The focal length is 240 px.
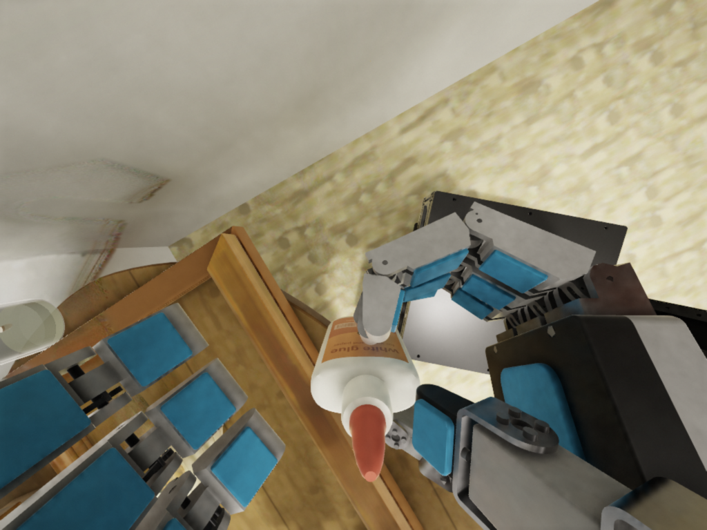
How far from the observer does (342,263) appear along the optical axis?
3.581ft

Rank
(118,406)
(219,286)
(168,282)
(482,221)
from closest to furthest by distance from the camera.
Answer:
(118,406)
(482,221)
(219,286)
(168,282)

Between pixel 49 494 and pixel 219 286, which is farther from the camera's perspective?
pixel 219 286

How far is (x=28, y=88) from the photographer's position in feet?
0.95

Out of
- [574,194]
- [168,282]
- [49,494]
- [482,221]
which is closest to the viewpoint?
[49,494]

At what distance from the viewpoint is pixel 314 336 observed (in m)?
0.33

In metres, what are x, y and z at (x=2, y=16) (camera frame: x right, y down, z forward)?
(-0.335, -0.237, 0.227)

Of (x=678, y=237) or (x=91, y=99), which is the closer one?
(x=91, y=99)

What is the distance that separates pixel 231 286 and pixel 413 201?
3.081 feet

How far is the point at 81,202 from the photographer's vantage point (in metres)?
0.54

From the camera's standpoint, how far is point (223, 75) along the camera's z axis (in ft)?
1.36

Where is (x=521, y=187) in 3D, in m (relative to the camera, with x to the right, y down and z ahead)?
(0.730, -0.337, 1.033)

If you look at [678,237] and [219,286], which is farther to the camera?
[678,237]

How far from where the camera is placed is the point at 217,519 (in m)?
0.10

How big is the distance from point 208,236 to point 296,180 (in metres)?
0.48

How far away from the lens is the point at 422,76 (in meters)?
0.82

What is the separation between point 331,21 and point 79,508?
2.027 ft

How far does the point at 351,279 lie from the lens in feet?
3.60

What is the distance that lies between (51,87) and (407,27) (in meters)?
0.65

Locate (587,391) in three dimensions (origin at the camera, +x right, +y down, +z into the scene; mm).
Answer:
(92, 50, 93)

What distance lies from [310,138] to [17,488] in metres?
0.98

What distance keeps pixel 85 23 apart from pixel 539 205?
1.35 meters

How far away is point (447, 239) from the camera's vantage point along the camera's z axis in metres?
0.13
